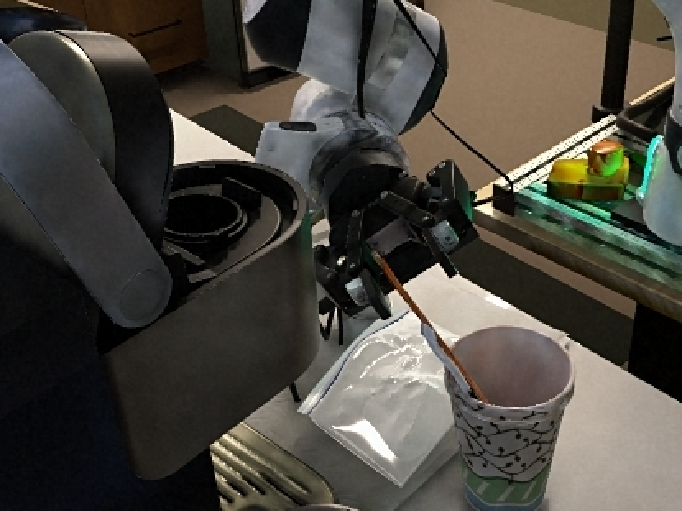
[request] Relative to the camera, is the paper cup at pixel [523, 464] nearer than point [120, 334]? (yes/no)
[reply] No.
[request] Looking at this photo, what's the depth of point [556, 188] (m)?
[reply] 1.170 m.
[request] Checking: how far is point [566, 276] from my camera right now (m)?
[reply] 2.375 m.
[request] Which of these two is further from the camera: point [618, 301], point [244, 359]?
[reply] Point [618, 301].
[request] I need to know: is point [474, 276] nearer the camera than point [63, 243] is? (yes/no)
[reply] No.
